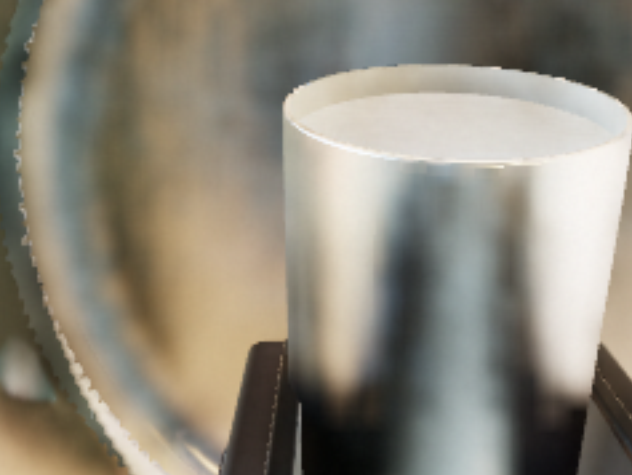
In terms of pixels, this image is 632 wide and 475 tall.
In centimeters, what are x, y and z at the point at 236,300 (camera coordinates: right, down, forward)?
(-1.5, 1.1, 15.5)

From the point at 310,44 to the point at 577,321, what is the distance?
78mm

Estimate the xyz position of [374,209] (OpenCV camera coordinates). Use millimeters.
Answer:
(5, -2, 66)

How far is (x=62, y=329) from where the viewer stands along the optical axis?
15.4 cm

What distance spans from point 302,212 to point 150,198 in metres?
0.082

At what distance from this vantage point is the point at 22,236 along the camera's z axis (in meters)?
0.146

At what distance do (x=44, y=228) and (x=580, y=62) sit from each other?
0.310 ft

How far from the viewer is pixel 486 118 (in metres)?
0.082

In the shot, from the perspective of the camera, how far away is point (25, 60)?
0.443 feet

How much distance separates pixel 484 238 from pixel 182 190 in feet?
0.300

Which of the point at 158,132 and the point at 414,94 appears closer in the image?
the point at 414,94

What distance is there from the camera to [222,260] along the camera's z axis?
152mm

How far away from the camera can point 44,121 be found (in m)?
0.143

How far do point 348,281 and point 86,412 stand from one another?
100 mm

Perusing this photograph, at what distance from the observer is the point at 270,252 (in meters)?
0.150

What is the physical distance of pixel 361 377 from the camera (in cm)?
7.3

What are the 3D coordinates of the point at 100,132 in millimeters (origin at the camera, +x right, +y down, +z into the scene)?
(-37, -18, 146)

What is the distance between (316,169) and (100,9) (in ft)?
0.272

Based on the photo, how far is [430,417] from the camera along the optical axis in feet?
0.235
